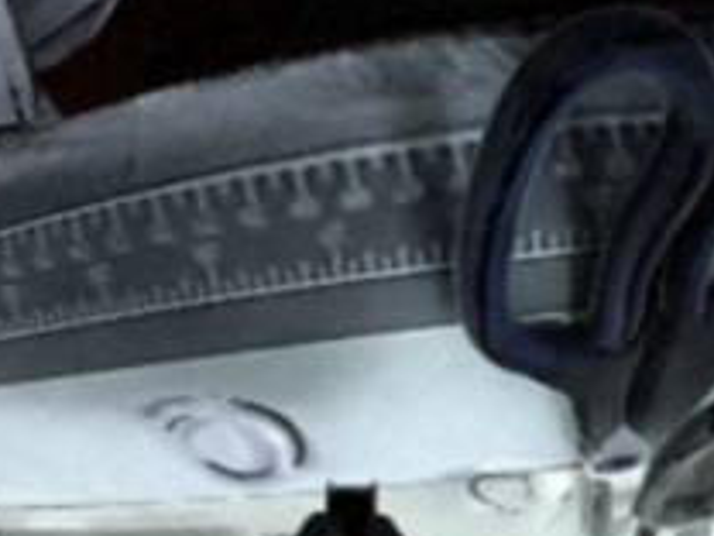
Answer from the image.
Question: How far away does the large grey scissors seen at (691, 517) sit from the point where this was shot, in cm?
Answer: around 19.0 cm

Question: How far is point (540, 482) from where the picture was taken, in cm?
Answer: around 19.3 cm

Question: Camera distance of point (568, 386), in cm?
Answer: around 12.6 cm

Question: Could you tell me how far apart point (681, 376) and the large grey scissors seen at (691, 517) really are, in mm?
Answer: around 100 mm

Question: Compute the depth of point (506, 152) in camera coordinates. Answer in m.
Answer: around 0.086 m

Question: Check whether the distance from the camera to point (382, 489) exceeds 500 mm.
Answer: no

